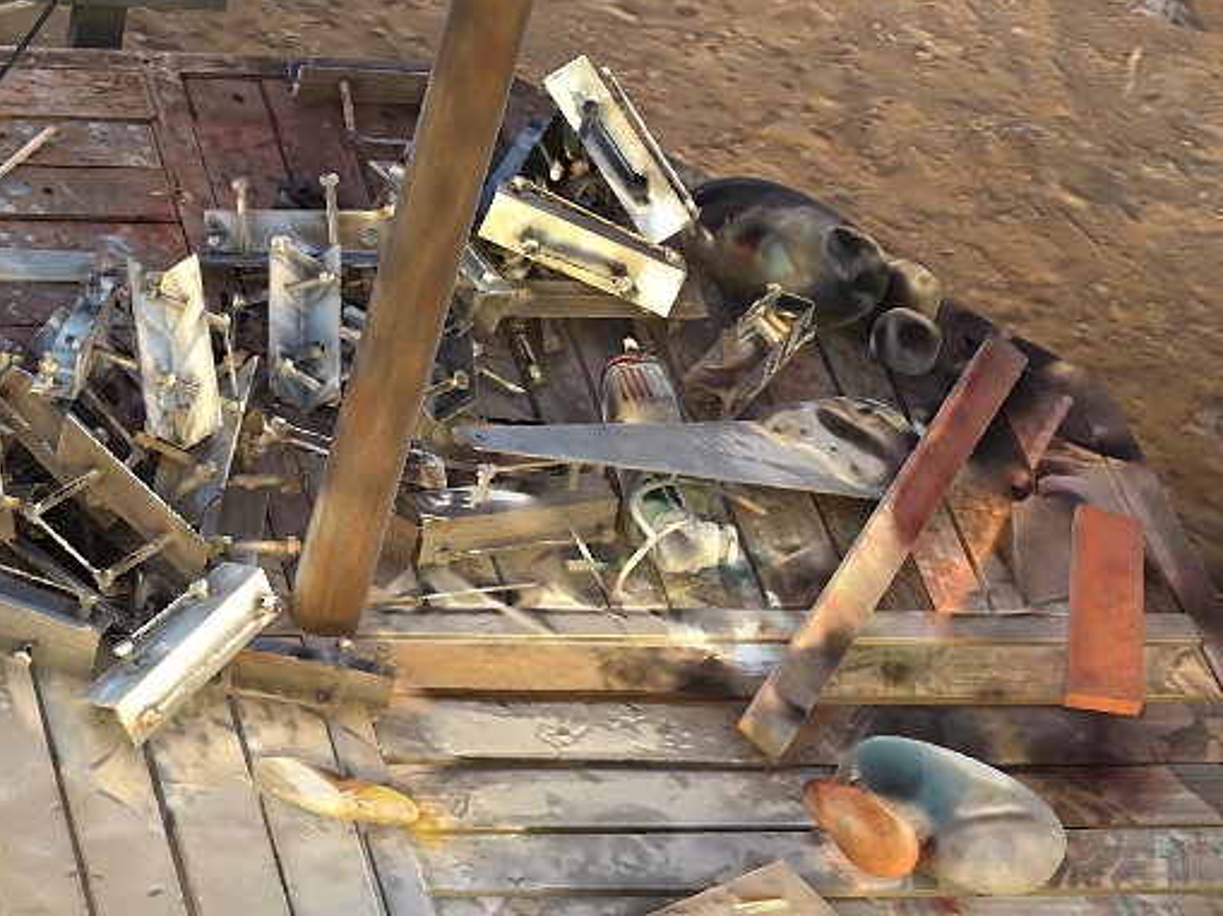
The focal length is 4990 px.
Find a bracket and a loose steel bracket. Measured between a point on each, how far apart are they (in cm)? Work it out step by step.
Bracket: at (649, 203), depth ≈ 410.0 cm
Loose steel bracket: at (717, 383), depth ≈ 402.8 cm
Difference in the image plane ≈ 15.4 cm
Depth difference = 410.0 - 402.8 = 7.2 cm
Total distance = sqrt(difference in the image plane^2 + depth difference^2) = sqrt(15.4^2 + 7.2^2) = 17.0 cm
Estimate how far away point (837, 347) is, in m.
4.172
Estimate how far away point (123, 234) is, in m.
4.119
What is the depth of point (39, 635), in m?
3.647
